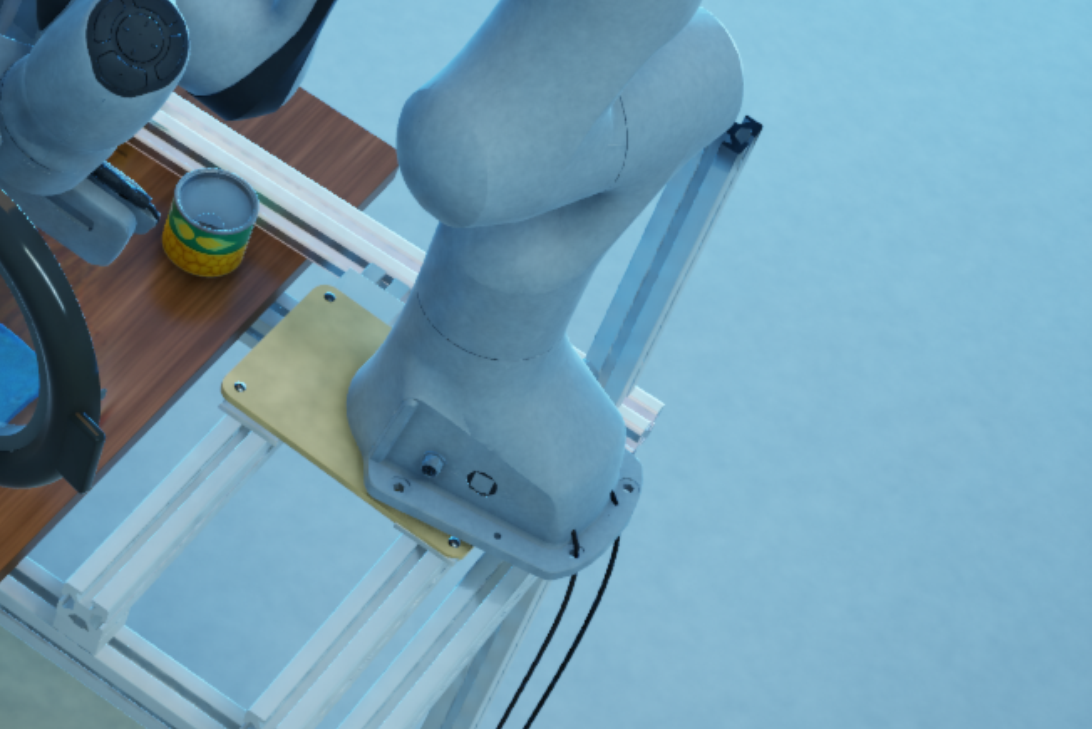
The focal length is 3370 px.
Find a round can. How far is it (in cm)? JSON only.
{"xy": [176, 243], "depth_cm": 255.5}
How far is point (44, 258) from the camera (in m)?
2.103
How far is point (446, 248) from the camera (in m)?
2.284
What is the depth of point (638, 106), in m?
2.167
